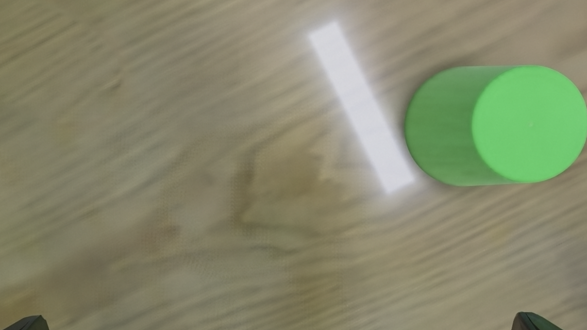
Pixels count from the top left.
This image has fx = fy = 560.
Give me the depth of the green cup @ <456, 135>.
22 cm
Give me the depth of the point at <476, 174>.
23 cm
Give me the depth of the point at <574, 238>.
29 cm
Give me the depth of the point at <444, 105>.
24 cm
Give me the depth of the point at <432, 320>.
30 cm
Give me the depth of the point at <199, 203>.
29 cm
